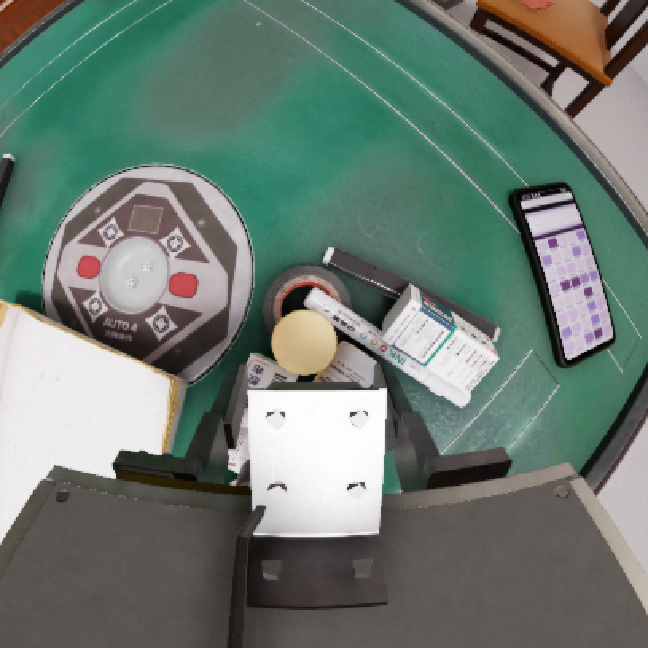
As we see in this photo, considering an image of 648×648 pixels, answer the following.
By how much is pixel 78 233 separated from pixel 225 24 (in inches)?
10.50

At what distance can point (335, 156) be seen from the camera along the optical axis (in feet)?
0.947

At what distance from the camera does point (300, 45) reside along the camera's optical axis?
29.6 centimetres

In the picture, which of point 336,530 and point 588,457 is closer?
point 336,530

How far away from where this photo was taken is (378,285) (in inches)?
10.50

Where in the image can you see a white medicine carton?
(408,320)

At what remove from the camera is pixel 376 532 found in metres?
0.074

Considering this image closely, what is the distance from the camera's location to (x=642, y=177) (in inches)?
45.58

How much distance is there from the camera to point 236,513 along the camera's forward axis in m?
0.080

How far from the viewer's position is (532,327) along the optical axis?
288 mm

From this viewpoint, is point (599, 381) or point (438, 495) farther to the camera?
point (599, 381)

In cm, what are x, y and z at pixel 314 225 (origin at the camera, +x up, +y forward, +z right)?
(7.7, 28.3, -0.7)

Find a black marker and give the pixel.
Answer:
(395,290)

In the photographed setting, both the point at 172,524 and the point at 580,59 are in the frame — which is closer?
the point at 172,524

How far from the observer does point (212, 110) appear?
28.6 centimetres

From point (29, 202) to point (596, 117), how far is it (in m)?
1.921

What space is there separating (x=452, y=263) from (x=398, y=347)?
94 mm

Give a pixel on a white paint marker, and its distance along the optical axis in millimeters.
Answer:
(355, 327), 249 millimeters

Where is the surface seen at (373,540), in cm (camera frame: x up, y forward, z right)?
(-4.8, 7.3, 1.1)

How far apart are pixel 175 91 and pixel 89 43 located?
6.66 inches

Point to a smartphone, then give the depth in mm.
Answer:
[569,263], 281 mm
